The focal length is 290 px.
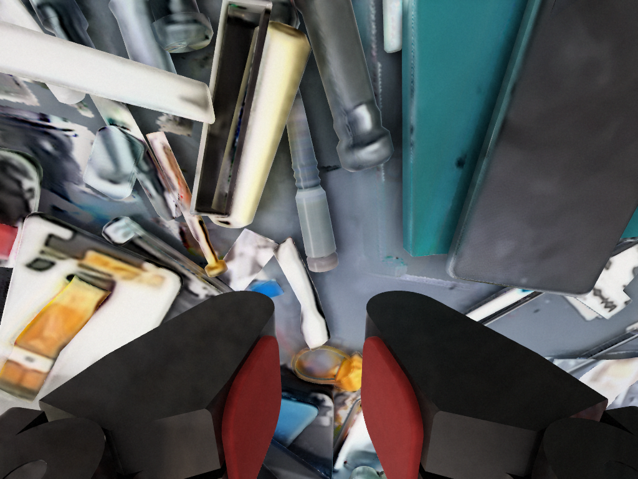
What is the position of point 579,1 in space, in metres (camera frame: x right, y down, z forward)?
(0.087, -0.079, 0.098)

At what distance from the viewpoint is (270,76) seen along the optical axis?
0.10 metres

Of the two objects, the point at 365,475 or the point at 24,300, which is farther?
the point at 365,475

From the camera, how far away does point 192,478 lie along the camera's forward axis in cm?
6.5

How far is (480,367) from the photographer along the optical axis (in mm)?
68

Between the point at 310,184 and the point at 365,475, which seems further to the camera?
the point at 365,475

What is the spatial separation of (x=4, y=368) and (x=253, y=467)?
0.556 ft

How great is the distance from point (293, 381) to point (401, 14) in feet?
0.66

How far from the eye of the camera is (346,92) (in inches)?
4.47

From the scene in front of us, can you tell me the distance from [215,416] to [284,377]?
0.461ft

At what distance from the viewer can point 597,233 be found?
0.13 metres

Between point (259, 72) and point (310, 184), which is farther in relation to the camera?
point (310, 184)

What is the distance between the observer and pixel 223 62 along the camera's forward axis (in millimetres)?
104

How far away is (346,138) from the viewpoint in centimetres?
12.2

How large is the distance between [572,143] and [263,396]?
0.470 feet

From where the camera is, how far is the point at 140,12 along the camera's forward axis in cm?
10.9

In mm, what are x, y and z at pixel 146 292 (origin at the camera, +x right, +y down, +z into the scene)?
(-88, 27, 150)
